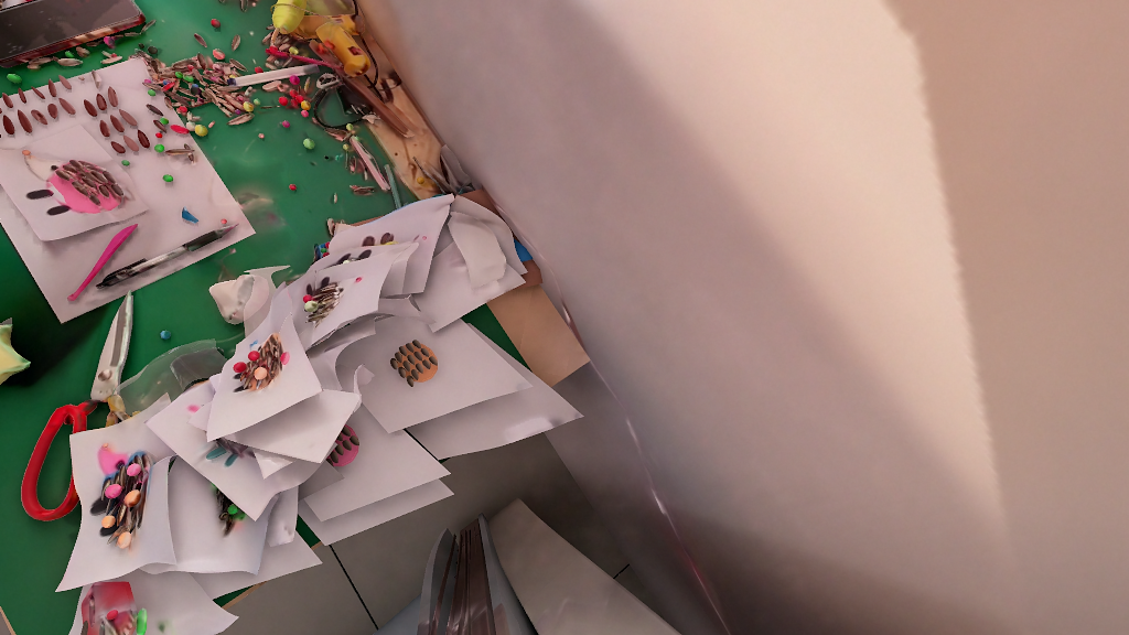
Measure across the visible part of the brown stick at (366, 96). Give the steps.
Actual size ≈ 13.6 cm
Opposite edges: (339, 69), (407, 137)
Apparent size = √((407 - 339)² + (137 - 69)²) = 96 px
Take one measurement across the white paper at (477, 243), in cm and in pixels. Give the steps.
Actual size ≈ 9.7 cm
Opposite edges: (467, 215), (491, 282)
Apparent size = √((491 - 467)² + (282 - 215)²) = 71 px
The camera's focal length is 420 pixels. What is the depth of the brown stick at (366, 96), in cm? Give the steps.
Distance from the camera = focal length × actual size / apparent size = 420 × 13.6 / 96 = 59.5 cm
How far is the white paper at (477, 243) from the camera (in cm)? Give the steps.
Distance from the camera = focal length × actual size / apparent size = 420 × 9.7 / 71 = 57.4 cm
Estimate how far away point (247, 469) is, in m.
0.404
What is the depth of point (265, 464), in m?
0.386
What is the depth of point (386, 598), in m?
1.089
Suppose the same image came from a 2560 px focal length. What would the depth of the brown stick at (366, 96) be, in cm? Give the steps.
Distance from the camera = focal length × actual size / apparent size = 2560 × 13.6 / 96 = 362.7 cm
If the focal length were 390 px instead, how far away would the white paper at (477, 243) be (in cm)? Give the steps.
Distance from the camera = focal length × actual size / apparent size = 390 × 9.7 / 71 = 53.3 cm
